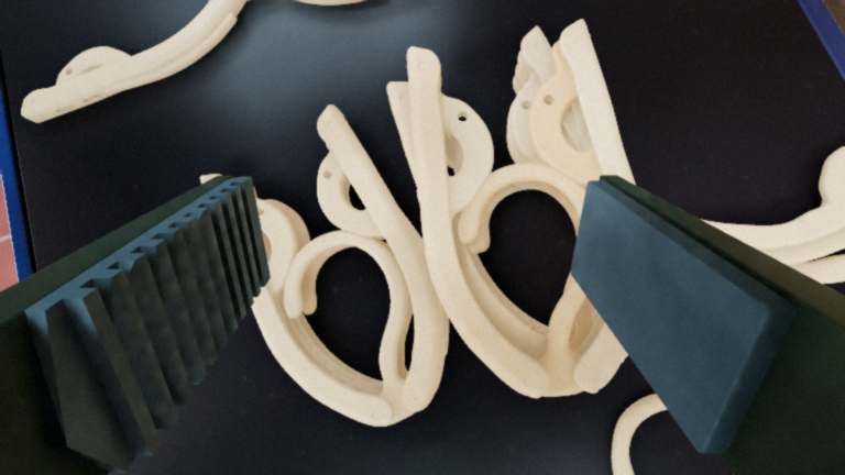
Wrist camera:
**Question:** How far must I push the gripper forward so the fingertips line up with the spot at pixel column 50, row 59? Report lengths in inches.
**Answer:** 6.1

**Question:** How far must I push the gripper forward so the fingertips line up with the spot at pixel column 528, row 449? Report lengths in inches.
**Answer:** 1.1

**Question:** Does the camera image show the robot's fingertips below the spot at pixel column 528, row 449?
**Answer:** Nope.

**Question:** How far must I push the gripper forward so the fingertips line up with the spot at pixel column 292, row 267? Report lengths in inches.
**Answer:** 2.4

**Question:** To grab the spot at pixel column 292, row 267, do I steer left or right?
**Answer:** left

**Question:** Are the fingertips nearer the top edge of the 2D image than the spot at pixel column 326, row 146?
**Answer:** Nope.

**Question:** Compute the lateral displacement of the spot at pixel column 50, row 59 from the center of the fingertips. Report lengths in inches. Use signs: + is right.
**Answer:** -7.8

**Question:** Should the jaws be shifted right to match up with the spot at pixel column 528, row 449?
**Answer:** Yep.

